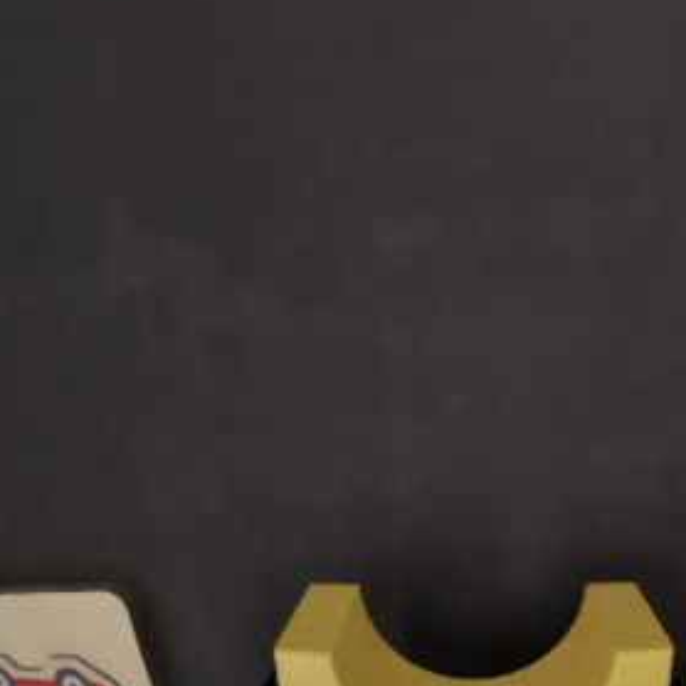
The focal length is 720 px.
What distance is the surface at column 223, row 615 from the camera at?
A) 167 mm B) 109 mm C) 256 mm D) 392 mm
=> A
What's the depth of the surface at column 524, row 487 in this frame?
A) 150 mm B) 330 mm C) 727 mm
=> A
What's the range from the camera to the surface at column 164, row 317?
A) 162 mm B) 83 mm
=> A
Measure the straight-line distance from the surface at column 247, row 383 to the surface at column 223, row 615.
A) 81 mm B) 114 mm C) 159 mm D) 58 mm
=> D
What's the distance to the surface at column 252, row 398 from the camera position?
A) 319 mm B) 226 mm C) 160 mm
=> C
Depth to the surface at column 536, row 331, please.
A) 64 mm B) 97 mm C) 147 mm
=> C
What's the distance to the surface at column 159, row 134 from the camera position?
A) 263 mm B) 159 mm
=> B
